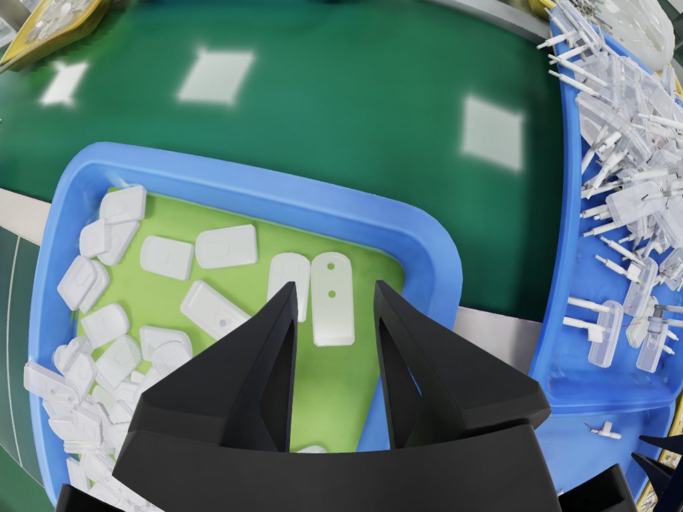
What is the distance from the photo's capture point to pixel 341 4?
0.23m

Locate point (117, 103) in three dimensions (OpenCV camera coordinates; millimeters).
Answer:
(-220, -150, 211)

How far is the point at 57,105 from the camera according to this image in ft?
0.69

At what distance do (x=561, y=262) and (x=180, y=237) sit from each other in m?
0.23

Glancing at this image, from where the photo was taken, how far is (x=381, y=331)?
104 millimetres

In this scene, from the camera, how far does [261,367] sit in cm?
6.0

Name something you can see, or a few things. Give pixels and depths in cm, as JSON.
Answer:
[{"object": "white plastic cover", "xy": [331, 320], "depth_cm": 15.0}]

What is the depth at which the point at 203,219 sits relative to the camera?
0.16m

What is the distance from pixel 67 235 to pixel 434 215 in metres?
0.26

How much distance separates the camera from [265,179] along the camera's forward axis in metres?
0.14

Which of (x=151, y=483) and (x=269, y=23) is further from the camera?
(x=269, y=23)

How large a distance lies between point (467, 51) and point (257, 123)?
8.19 inches

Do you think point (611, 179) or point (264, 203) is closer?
point (264, 203)

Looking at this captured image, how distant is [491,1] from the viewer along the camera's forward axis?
22.2 cm

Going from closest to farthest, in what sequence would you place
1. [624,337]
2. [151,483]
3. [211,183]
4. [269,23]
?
[151,483] → [211,183] → [624,337] → [269,23]

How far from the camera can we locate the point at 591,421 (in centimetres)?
17.0

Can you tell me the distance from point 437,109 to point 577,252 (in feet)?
0.51

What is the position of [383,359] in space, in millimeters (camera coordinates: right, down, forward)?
(14, 36, 99)
